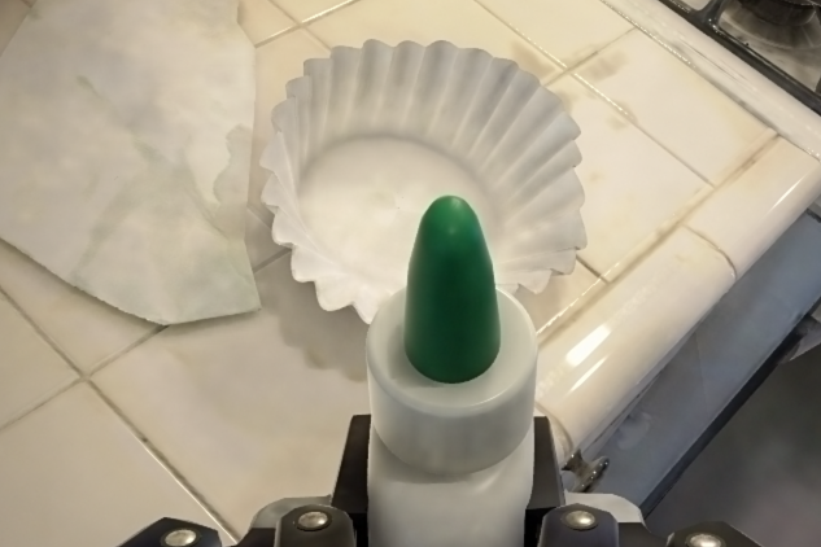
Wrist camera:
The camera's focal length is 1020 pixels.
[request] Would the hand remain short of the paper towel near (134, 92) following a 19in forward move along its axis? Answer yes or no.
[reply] No
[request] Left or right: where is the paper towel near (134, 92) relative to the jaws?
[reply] Left
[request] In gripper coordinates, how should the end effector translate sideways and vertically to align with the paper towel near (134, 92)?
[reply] Left by 6.1in and up by 1.3in
